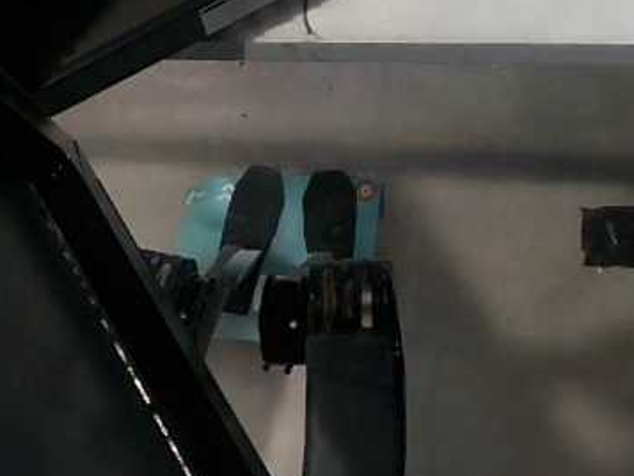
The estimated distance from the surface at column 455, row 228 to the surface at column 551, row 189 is sixteen centimetres.
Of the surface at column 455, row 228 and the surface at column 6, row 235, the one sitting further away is the surface at column 455, row 228.
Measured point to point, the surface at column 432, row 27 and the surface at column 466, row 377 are eighty centimetres apart.
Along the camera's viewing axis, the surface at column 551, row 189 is one hundred nineteen centimetres out.
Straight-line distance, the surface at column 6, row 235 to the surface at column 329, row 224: eighty-seven centimetres.
